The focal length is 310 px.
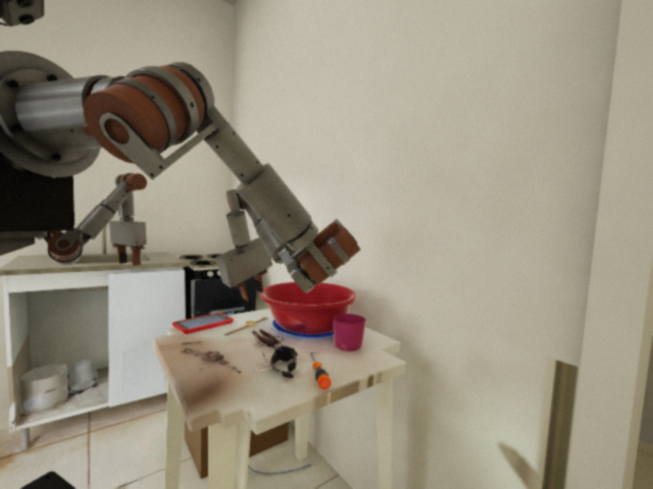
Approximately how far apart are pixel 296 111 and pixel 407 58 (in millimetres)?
711

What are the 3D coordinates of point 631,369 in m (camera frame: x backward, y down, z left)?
(-0.625, 0.249, -0.606)

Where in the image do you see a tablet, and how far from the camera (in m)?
[180, 325], 1.085 m

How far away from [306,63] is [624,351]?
1583 mm

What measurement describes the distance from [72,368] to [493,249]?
82.50 inches

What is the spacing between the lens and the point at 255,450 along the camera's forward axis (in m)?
1.485

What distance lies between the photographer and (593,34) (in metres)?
0.665

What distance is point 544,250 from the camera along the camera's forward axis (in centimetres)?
74.5

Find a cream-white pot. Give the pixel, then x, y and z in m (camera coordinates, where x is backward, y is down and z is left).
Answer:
(36, 395), at (-1.490, 0.719, 1.377)

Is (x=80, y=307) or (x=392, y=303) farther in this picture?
(x=80, y=307)

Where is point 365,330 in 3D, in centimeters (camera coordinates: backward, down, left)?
(-115.2, 31.6, -14.4)

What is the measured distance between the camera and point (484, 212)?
2.810ft

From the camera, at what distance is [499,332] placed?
2.726 feet

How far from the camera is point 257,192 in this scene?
512mm

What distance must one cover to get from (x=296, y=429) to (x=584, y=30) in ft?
5.548

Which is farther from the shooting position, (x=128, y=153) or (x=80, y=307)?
(x=80, y=307)

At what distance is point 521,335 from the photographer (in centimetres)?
78.7

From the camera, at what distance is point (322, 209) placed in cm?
144.9

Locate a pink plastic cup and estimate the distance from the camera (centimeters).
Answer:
(350,333), 94.6 centimeters

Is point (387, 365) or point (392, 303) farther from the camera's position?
point (392, 303)
